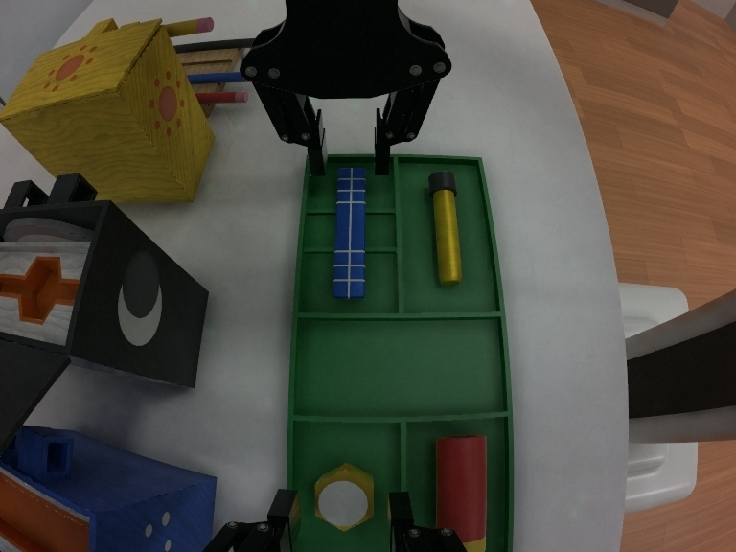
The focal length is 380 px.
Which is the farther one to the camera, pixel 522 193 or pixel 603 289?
pixel 522 193

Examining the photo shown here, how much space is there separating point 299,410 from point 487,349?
0.323ft

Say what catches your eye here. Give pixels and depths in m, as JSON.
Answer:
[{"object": "red cylinder", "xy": [452, 500], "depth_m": 0.141}, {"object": "yellow hexagonal prism", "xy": [342, 501], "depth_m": 0.132}, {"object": "blue slab", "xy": [352, 177], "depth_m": 0.215}, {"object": "yellow box", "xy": [131, 126], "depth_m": 0.153}, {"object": "grey disc", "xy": [80, 233], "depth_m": 0.119}, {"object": "black pencil", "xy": [198, 48], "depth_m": 0.264}]

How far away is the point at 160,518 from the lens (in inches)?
4.24

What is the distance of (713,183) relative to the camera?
1.164m

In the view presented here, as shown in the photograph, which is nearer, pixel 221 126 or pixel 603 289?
pixel 603 289

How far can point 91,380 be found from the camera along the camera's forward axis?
0.593ft

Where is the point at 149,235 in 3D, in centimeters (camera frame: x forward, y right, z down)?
(21.5, -13.8, -2.6)

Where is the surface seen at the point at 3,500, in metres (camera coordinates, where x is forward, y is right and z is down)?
(0.090, -0.157, 0.097)

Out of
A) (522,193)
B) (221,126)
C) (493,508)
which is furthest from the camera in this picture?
(221,126)

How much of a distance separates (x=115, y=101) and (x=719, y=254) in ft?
5.678

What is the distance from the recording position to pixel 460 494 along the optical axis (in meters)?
0.141

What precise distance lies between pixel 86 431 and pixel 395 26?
0.858 ft

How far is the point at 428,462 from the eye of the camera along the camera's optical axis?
6.55 inches

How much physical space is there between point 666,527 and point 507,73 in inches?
50.67

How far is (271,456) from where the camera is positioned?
0.559 ft

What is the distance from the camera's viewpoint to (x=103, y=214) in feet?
0.351

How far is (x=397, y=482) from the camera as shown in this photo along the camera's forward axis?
163mm
